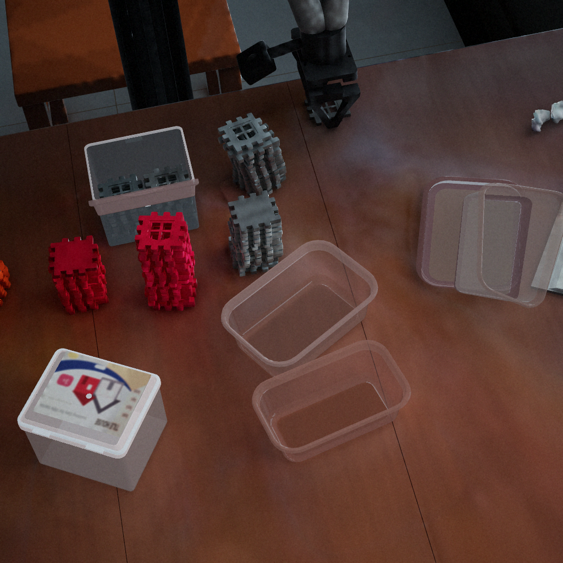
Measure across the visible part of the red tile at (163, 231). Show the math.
True span ≈ 5.4 cm
Edge pixels: (137, 231), (184, 232)
Span in the image = sqrt((184 - 137)^2 + (232 - 231)^2) = 47 px
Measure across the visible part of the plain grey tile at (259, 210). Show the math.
True span ≈ 5.3 cm
Edge pixels: (232, 217), (277, 206)
Span in the image = sqrt((277 - 232)^2 + (217 - 206)^2) = 46 px
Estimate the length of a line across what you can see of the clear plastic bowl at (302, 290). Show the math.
True span ≈ 16.5 cm
Edge pixels: (243, 351), (358, 263)
Span in the image = sqrt((358 - 243)^2 + (351 - 263)^2) = 145 px
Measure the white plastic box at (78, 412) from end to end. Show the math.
True span ≈ 14.7 cm
Edge pixels: (29, 397), (159, 438)
Span in the image = sqrt((159 - 29)^2 + (438 - 397)^2) = 136 px
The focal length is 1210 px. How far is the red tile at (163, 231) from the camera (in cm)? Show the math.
Distance from the camera = focal length * true span / span in the image = 1210 * 5.4 / 47 = 139.0 cm
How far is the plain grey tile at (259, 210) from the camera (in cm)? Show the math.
Distance from the camera = focal length * true span / span in the image = 1210 * 5.3 / 46 = 139.4 cm
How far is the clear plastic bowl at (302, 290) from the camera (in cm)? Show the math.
Distance from the camera = focal length * true span / span in the image = 1210 * 16.5 / 145 = 137.7 cm
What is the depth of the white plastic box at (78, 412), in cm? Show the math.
Distance from the camera = focal length * true span / span in the image = 1210 * 14.7 / 136 = 130.8 cm
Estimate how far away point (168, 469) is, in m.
1.29
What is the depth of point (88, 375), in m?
1.26
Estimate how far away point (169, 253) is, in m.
1.32
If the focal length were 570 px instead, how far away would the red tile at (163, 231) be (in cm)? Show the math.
Distance from the camera = focal length * true span / span in the image = 570 * 5.4 / 47 = 65.5 cm
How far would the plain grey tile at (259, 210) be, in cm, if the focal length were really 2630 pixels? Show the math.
Distance from the camera = focal length * true span / span in the image = 2630 * 5.3 / 46 = 303.0 cm
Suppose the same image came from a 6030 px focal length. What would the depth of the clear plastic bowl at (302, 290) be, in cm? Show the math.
Distance from the camera = focal length * true span / span in the image = 6030 * 16.5 / 145 = 686.2 cm
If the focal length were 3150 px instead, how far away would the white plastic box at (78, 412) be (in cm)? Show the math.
Distance from the camera = focal length * true span / span in the image = 3150 * 14.7 / 136 = 340.5 cm
